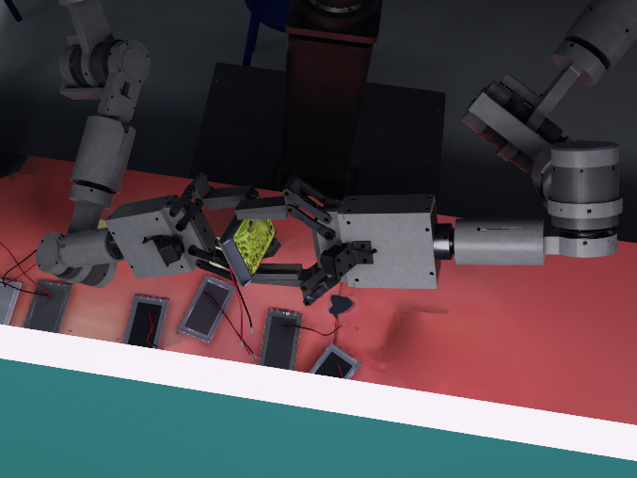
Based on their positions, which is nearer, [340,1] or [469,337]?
[340,1]

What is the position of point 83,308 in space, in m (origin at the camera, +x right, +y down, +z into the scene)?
(-0.389, 0.115, 1.386)

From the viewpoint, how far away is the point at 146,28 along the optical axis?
104.96 inches

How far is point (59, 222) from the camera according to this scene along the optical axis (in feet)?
4.79

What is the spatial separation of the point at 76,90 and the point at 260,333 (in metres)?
0.48

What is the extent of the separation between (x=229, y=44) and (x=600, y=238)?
2019 millimetres

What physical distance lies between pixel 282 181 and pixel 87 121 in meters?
0.62

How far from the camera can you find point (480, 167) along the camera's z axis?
2498 millimetres

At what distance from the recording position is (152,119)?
2.50 m

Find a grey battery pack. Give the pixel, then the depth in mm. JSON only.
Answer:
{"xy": [198, 319], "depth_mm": 1376}

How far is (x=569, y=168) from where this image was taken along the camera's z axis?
0.80 meters

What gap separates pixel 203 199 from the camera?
96.7 cm

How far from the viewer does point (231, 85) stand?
2.06 metres

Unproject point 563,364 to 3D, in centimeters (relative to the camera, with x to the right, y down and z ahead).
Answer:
(39.3, 20.3, 140.4)

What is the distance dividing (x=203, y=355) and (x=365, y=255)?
562 millimetres

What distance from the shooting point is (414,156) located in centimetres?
199.1

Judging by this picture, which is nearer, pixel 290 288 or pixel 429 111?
pixel 290 288

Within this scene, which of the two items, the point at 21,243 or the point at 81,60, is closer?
the point at 81,60

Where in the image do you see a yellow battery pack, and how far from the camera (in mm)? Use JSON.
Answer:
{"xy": [243, 251], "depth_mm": 904}
